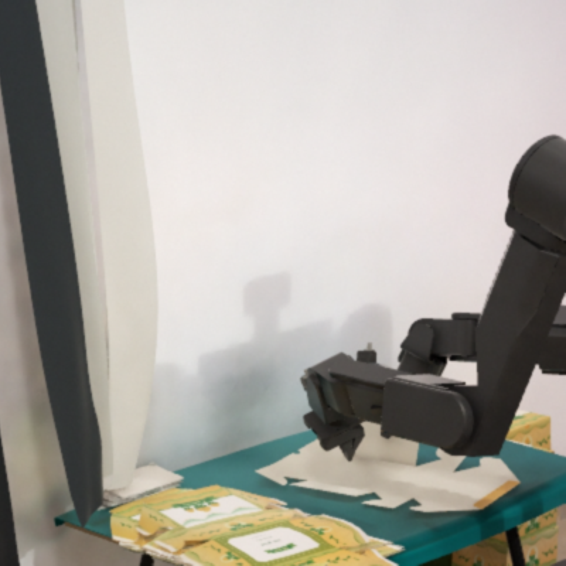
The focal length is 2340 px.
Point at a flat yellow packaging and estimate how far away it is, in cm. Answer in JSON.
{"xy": [212, 512], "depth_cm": 352.6}
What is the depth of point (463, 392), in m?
3.32
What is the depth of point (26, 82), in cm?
338.3
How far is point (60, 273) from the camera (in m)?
3.46
